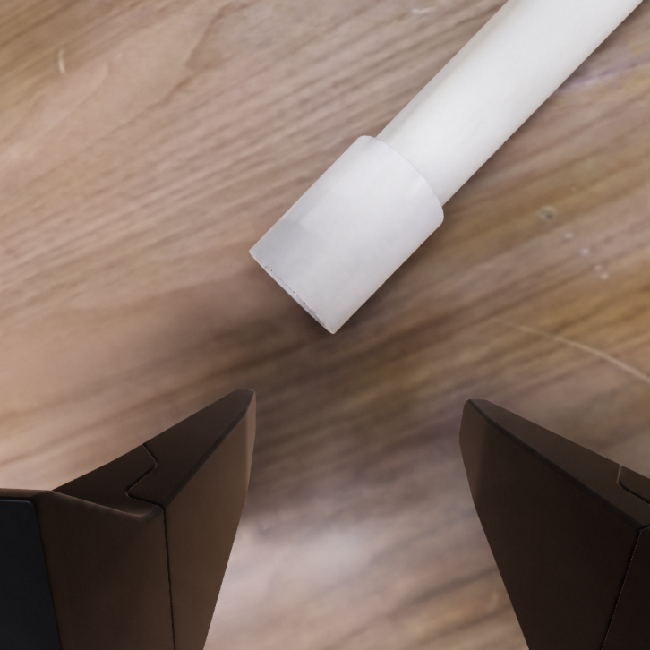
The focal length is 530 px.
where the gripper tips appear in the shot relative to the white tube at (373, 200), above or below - Below
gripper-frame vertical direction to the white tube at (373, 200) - Up
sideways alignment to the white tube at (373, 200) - Right: 0.005 m
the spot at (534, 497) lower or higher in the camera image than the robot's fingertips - Lower
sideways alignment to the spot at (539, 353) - Right: 0.056 m
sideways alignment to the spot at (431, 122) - Right: 0.020 m
